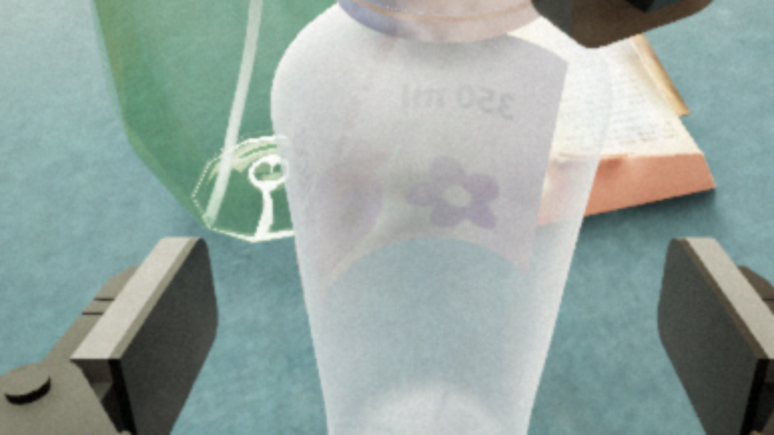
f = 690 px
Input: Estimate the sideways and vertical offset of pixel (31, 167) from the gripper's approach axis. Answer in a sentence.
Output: It's 181 mm to the left and 48 mm down in the gripper's frame.
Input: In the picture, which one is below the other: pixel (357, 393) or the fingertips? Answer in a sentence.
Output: Pixel (357, 393) appears below the fingertips in the picture.
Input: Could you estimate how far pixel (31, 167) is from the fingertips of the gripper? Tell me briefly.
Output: My estimate: 250 mm.
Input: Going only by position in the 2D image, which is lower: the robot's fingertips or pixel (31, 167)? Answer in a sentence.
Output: In the 2D image, the robot's fingertips appear lower than pixel (31, 167).
